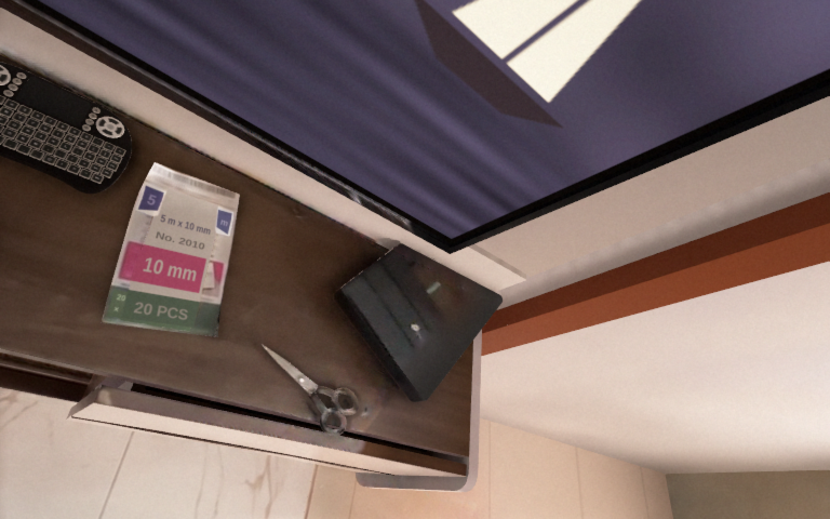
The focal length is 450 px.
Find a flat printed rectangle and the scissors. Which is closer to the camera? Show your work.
Flat printed rectangle: at (188, 289), depth ~ 47.7 cm
Scissors: at (338, 410), depth ~ 53.4 cm
Compare the depths: 47.7 < 53.4
Answer: flat printed rectangle
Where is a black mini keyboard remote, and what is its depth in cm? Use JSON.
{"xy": [34, 115], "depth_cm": 42.3}
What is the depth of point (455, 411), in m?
0.661
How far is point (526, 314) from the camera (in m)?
0.869
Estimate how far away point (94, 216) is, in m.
0.445
